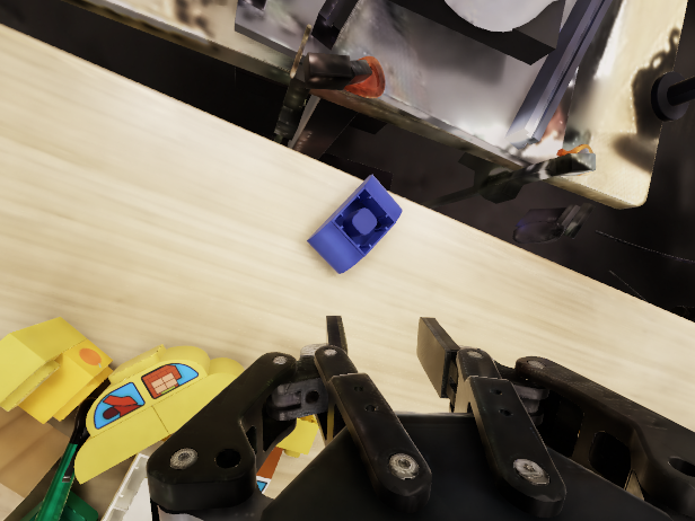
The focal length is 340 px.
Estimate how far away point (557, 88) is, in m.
0.345
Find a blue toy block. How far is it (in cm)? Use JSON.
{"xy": [350, 221], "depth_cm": 21.4}
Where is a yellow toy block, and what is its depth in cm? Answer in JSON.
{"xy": [51, 360], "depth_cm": 16.0}
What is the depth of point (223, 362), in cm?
20.8
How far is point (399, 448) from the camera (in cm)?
7.3
